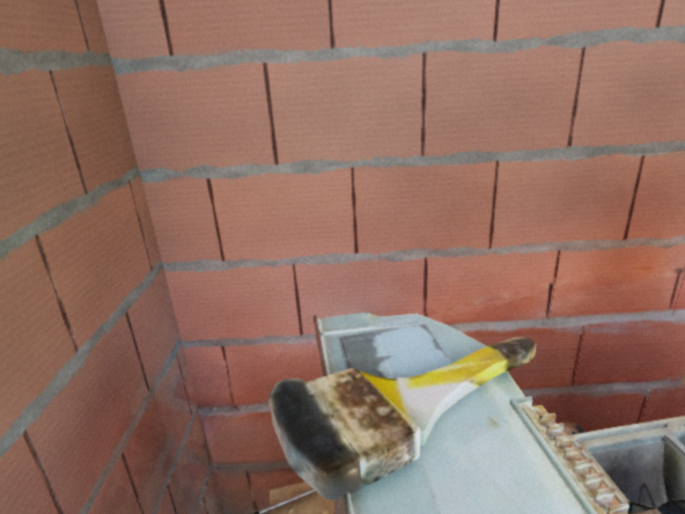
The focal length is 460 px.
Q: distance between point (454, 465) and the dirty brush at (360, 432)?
approx. 0.053 meters
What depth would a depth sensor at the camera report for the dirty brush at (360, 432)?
approx. 0.246 meters
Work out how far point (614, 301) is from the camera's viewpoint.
approx. 1.082 meters
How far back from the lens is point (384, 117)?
approx. 0.910 meters
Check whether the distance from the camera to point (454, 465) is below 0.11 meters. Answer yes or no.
no
